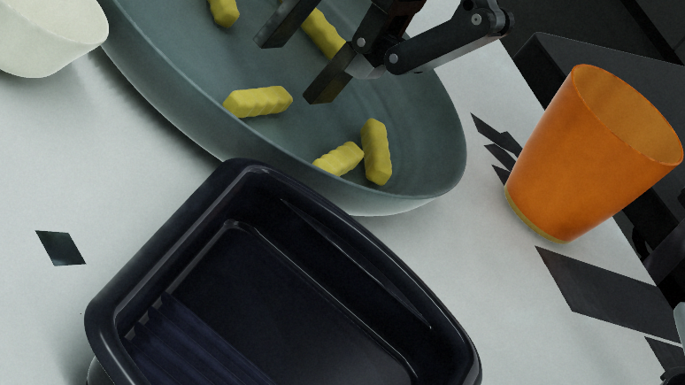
the orange cup at pixel x=556, y=170 span across	2.6 inches
the orange cup at pixel x=556, y=170 len	4.0 inches
camera-nearest of the orange cup at pixel x=556, y=170 and the cream bowl at pixel x=51, y=18	The cream bowl
